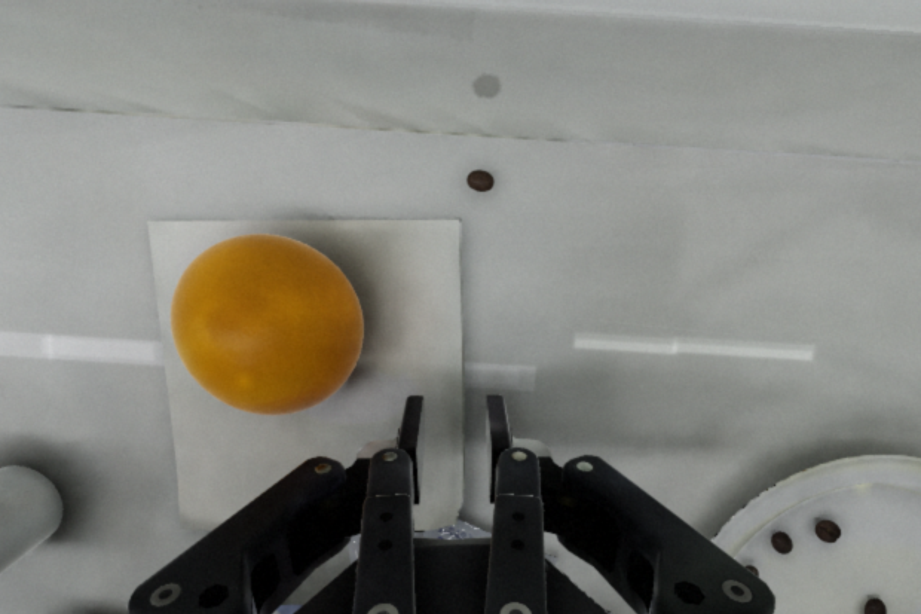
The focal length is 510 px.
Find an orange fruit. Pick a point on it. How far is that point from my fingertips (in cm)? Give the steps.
Where the fingertips would meet: at (455, 417), depth ≈ 19.4 cm
Orange fruit: at (293, 304), depth ≈ 15.5 cm
Ahead = object depth − fingertip depth = 15.5 − 19.4 = -3.9 cm
Right of the fingertips ≈ -4.9 cm
Down from the fingertips ≈ -3.9 cm
Distance = √(ahead² + right² + down²) = √((-3.9)² + (-4.9)² + (-3.9)²) = 7.4 cm
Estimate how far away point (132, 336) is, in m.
0.21
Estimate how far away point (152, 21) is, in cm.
11.1
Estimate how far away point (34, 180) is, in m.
0.20
